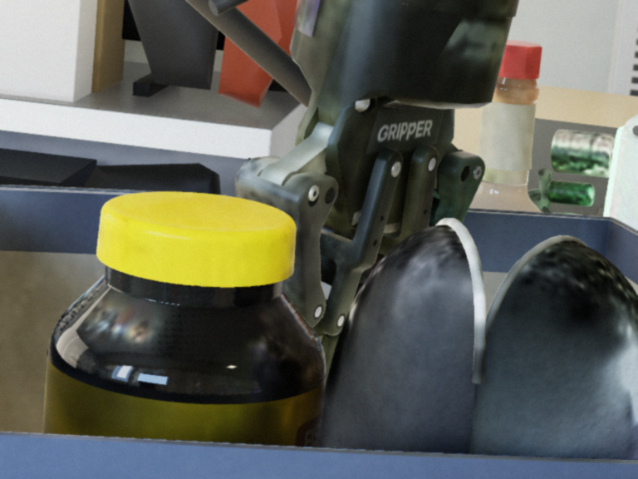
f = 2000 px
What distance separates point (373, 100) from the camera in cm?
68.3 centimetres

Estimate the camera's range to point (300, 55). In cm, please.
69.3 centimetres

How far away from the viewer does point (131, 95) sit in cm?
268.9 centimetres

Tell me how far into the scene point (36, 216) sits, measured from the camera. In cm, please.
79.4 centimetres

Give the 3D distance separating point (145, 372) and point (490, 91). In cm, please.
20.8 centimetres

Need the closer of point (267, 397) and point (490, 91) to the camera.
point (267, 397)

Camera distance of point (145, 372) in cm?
53.9 centimetres

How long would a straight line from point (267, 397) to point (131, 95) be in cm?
216.9 centimetres

